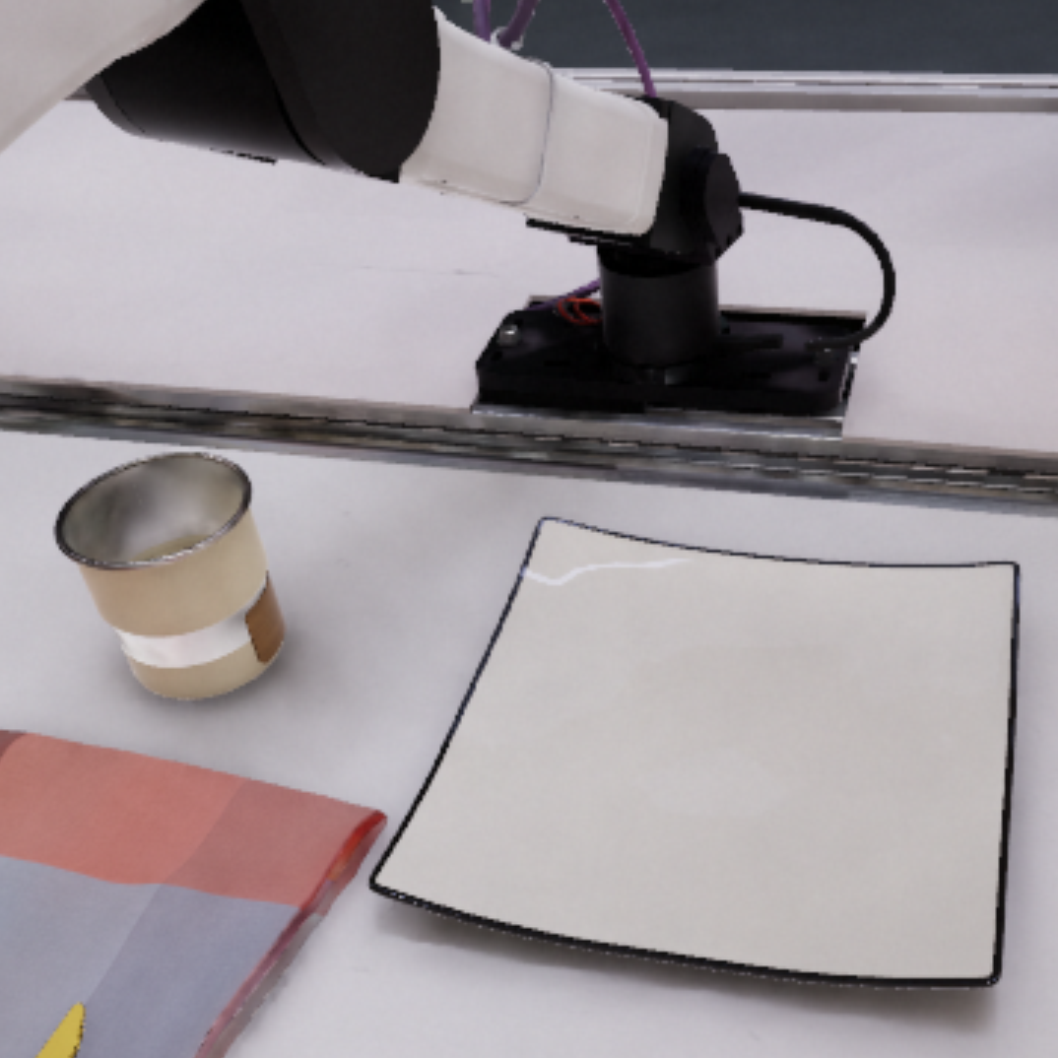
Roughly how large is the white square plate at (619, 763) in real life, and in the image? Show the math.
True size: about 21.9 cm
Edges: (449, 727), (1013, 782)
Size in the image = sqrt((1013 - 449)^2 + (782 - 727)^2) = 567 px
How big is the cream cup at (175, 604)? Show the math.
True size: about 10.5 cm
Edges: (139, 458), (199, 696)
Size in the image = sqrt((199 - 139)^2 + (696 - 458)^2) = 245 px
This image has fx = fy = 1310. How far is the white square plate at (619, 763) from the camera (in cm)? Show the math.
Distance = focal length * true size / size in the image = 1310 * 21.9 / 567 = 50.6 cm
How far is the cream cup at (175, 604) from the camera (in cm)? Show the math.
Distance = focal length * true size / size in the image = 1310 * 10.5 / 245 = 56.1 cm
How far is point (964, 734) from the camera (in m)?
0.506
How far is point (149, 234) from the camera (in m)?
0.907
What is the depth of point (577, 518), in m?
0.644
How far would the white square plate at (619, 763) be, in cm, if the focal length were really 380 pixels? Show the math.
Distance = focal length * true size / size in the image = 380 * 21.9 / 567 = 14.7 cm
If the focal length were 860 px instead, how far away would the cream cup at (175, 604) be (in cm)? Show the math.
Distance = focal length * true size / size in the image = 860 * 10.5 / 245 = 36.9 cm
